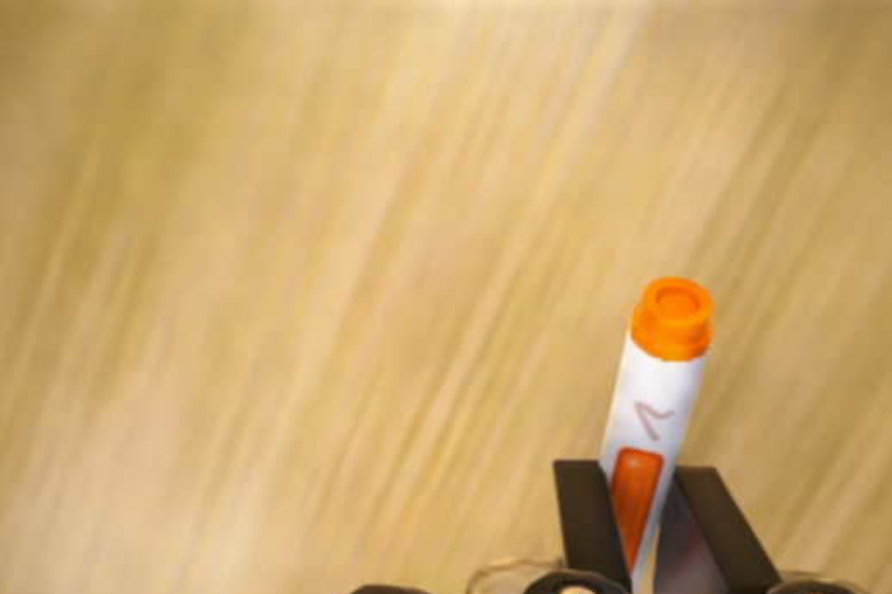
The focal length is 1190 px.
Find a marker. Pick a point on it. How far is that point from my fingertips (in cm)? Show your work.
Where the fingertips would meet: pixel (627, 524), depth ≈ 17.1 cm
Marker: pixel (644, 436), depth ≈ 15.4 cm
Forward = object depth − fingertip depth = 15.4 − 17.1 = -1.7 cm
Right of the fingertips ≈ 0.0 cm
Down from the fingertips ≈ -1.4 cm
Distance = √(forward² + right² + down²) = √((-1.7)² + 0.0² + (-1.4)²) = 2.2 cm
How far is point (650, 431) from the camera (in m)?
0.153
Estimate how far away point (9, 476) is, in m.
0.275
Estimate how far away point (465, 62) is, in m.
0.240
